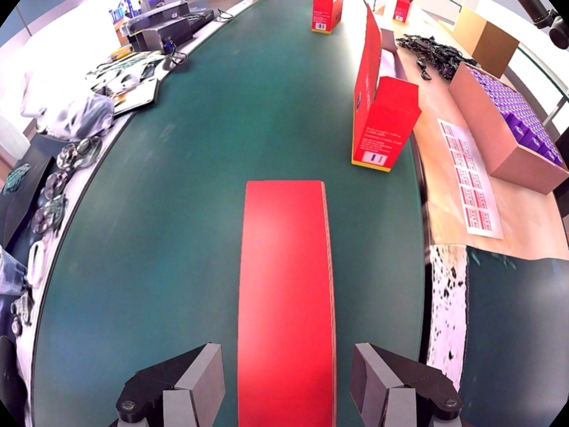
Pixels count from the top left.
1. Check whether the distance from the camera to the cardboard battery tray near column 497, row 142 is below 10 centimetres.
No
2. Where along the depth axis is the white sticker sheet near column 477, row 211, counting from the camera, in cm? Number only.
21
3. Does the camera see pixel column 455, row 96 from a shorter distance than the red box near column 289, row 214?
No
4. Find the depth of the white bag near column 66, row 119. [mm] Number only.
226
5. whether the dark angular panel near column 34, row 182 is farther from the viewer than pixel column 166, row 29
No
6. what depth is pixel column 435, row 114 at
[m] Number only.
0.28
